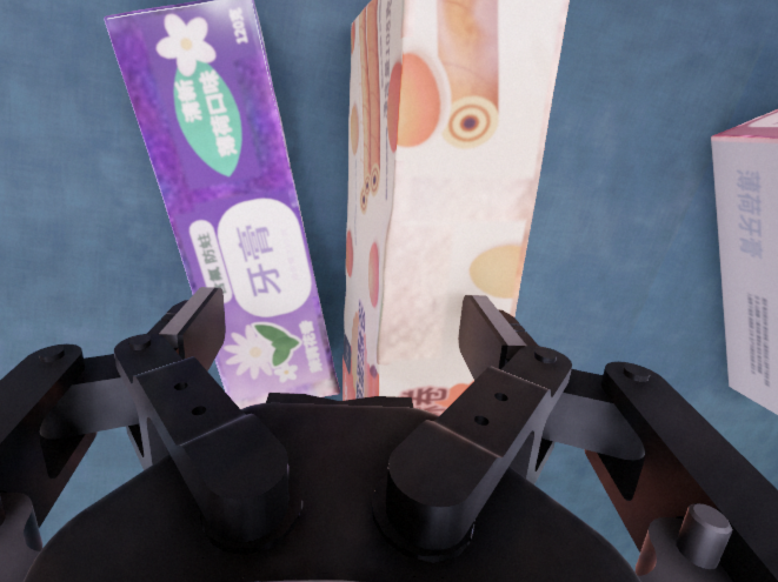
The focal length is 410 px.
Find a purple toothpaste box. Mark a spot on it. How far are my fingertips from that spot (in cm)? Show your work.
Where the fingertips would meet: at (342, 308), depth ~ 15.5 cm
Purple toothpaste box: at (198, 107), depth ~ 16.6 cm
Ahead = object depth - fingertip depth = 16.6 - 15.5 = 1.1 cm
Right of the fingertips ~ -5.8 cm
Down from the fingertips ~ -7.9 cm
Distance = sqrt(ahead**2 + right**2 + down**2) = sqrt(1.1**2 + (-5.8)**2 + (-7.9)**2) = 9.9 cm
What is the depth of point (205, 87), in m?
0.164
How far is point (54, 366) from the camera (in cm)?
9.4
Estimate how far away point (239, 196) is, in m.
0.178
